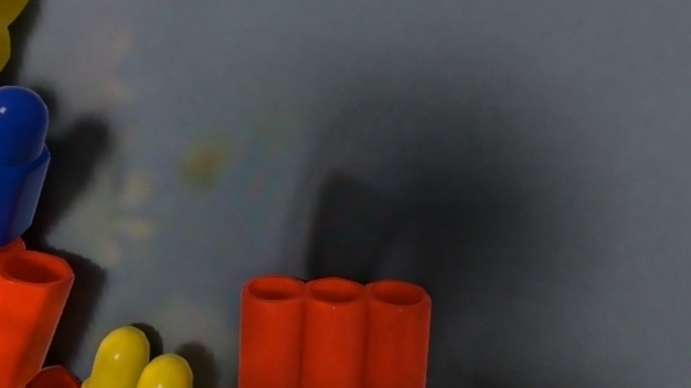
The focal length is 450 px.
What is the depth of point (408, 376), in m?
0.10
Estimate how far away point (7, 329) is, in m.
0.09
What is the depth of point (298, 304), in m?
0.10
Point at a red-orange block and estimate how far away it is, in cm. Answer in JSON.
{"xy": [326, 360], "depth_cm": 9.7}
